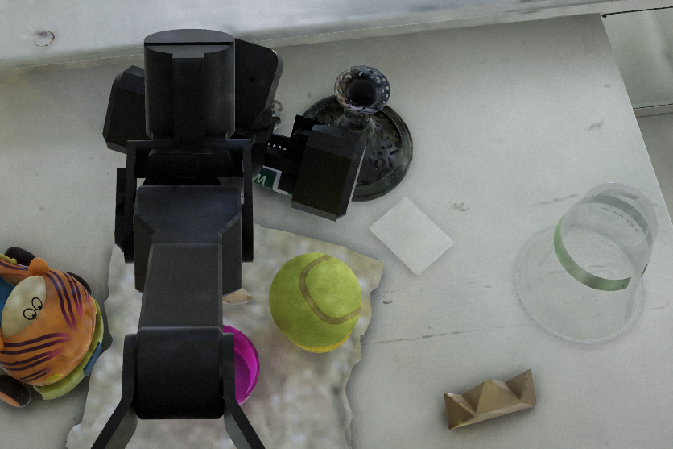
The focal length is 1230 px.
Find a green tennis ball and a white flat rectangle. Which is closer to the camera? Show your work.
Green tennis ball: pixel (310, 305), depth ≈ 80.7 cm
White flat rectangle: pixel (412, 248), depth ≈ 92.0 cm
Comparison: 80.7 < 92.0
Answer: green tennis ball
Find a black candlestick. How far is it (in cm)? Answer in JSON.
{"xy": [361, 100], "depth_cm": 92.2}
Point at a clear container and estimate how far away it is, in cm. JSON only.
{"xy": [578, 272], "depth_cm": 83.3}
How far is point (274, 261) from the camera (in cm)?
91.0
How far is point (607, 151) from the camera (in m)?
0.965
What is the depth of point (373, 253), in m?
0.921
